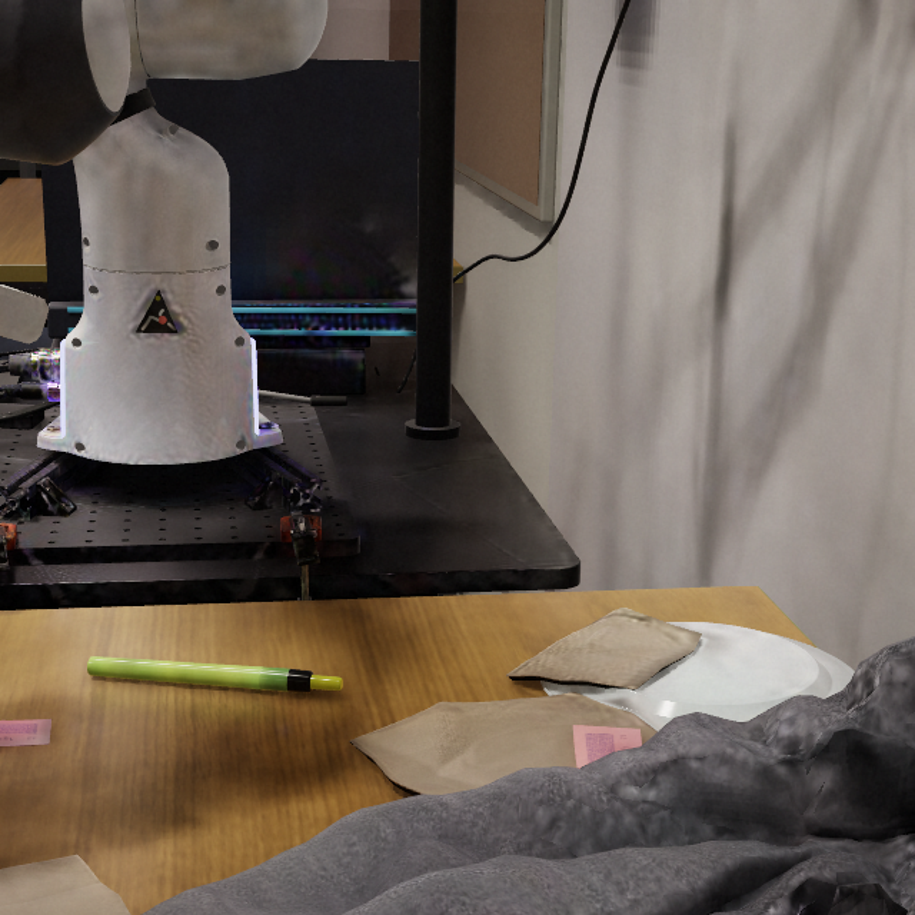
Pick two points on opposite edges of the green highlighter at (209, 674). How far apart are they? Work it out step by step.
True size ≈ 15.2 cm
Endpoints: (87, 667), (343, 683)
Size in pixels = sqrt((343 - 87)^2 + (683 - 667)^2) = 256 px
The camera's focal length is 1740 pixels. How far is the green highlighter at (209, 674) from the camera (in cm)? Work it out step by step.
Distance = focal length * true size / size in pixels = 1740 * 15.2 / 256 = 103.3 cm
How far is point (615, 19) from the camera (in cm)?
193.0
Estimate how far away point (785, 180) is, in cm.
138.4
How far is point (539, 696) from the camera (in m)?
1.00
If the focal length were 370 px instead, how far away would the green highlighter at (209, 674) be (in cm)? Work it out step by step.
Distance = focal length * true size / size in pixels = 370 * 15.2 / 256 = 22.0 cm
